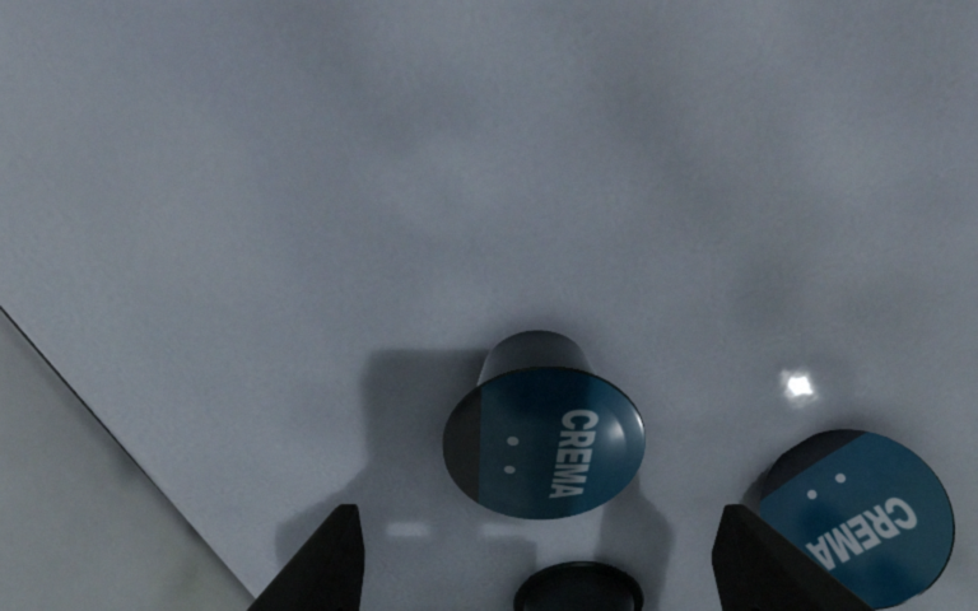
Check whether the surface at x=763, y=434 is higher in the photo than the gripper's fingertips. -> Yes
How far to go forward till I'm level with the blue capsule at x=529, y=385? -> 0.016 m
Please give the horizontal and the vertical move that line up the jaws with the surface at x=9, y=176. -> Left 0.101 m and up 0.048 m
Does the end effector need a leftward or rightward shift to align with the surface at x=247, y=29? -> Left
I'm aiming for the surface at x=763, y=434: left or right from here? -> Right
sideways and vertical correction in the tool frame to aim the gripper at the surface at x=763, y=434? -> Right 0.059 m and down 0.017 m
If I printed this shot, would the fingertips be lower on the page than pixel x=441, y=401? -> Yes
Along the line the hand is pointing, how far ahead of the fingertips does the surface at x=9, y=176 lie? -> 0.043 m
